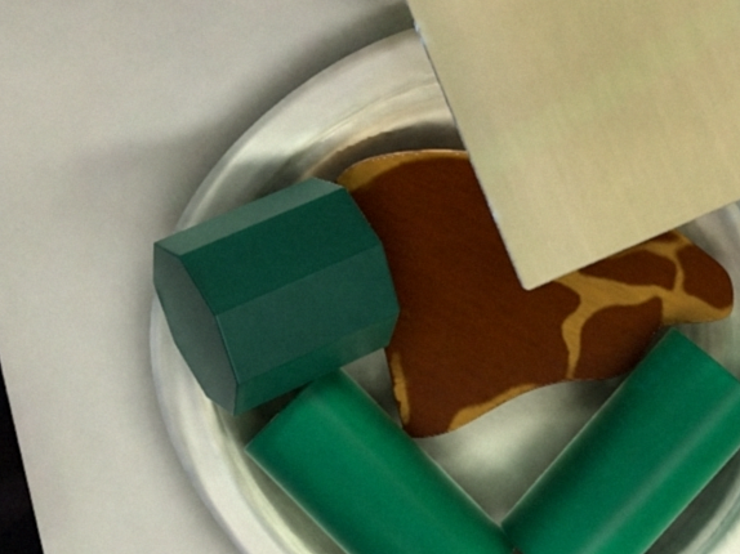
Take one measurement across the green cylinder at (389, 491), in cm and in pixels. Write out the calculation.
True span ≈ 2.9 cm
Opposite edges: (337, 544), (427, 454)
Apparent span = √((427 − 337)² + (544 − 454)²) = 127 px
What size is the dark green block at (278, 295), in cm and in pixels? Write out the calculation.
True span ≈ 4.0 cm
Opposite edges: (242, 206), (313, 379)
Apparent span = √((313 − 242)² + (379 − 206)²) = 187 px
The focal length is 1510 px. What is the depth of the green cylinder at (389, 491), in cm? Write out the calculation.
Distance = focal length × true span / apparent span = 1510 × 2.9 / 127 = 34.5 cm
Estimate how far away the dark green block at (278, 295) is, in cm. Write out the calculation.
Distance = focal length × true span / apparent span = 1510 × 4.0 / 187 = 32.3 cm
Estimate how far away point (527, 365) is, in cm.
34.4
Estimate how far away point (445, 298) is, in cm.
34.1
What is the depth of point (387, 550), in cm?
33.5
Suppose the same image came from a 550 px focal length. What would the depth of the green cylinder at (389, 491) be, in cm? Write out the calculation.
Distance = focal length × true span / apparent span = 550 × 2.9 / 127 = 12.6 cm
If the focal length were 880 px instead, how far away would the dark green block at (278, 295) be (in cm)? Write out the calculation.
Distance = focal length × true span / apparent span = 880 × 4.0 / 187 = 18.8 cm
